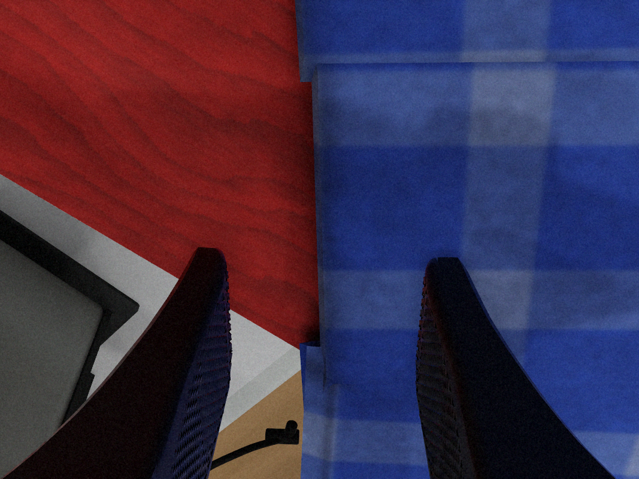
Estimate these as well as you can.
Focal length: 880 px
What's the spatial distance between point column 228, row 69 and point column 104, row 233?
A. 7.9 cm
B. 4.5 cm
B. 4.5 cm
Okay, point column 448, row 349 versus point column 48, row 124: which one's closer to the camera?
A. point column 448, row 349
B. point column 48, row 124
A. point column 448, row 349
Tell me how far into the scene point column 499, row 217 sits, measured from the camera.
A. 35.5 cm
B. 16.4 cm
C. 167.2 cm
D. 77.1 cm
B. 16.4 cm
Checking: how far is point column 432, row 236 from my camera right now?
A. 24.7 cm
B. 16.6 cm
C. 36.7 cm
B. 16.6 cm
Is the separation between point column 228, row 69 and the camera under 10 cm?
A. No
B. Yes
A. No
